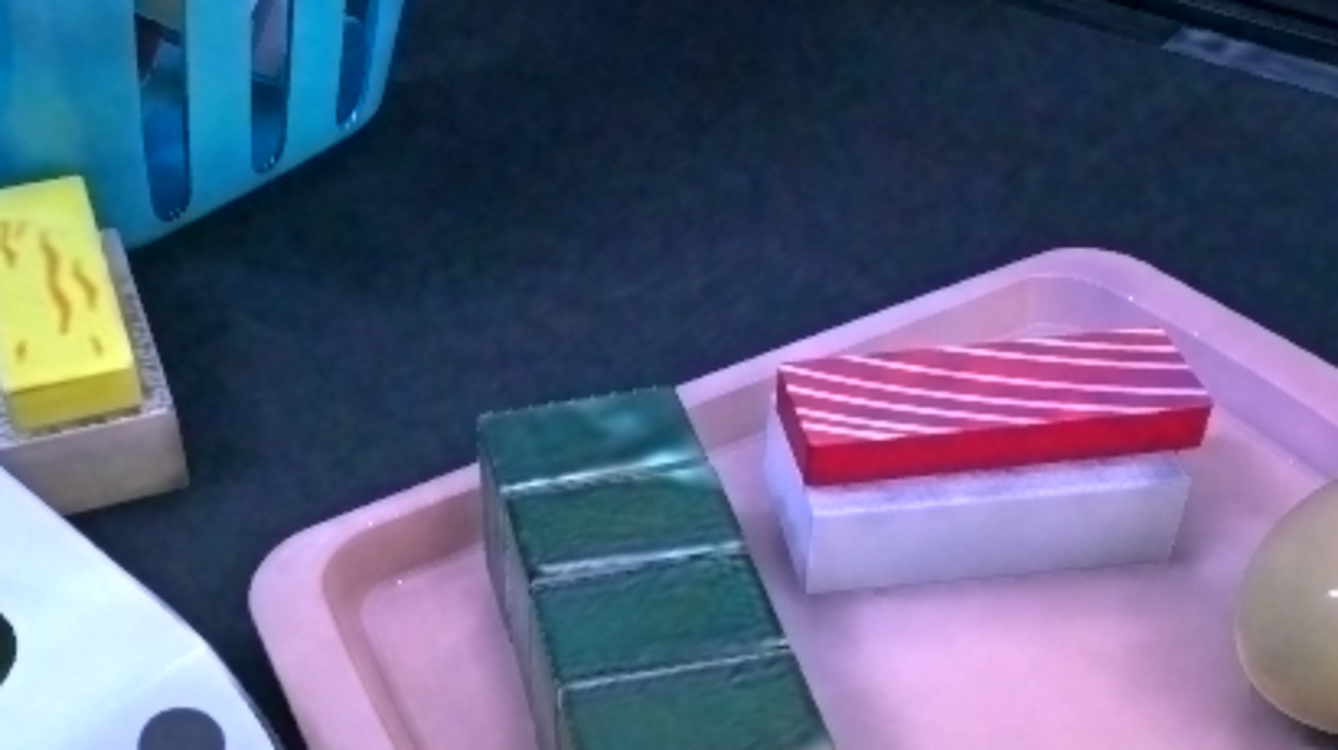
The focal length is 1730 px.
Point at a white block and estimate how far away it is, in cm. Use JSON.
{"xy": [1107, 507], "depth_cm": 31.7}
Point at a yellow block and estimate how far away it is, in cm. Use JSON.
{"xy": [60, 259], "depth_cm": 35.8}
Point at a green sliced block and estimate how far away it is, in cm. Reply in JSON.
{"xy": [549, 552], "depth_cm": 27.8}
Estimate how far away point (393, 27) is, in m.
0.442
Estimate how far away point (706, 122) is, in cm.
46.7
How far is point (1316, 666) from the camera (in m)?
0.273
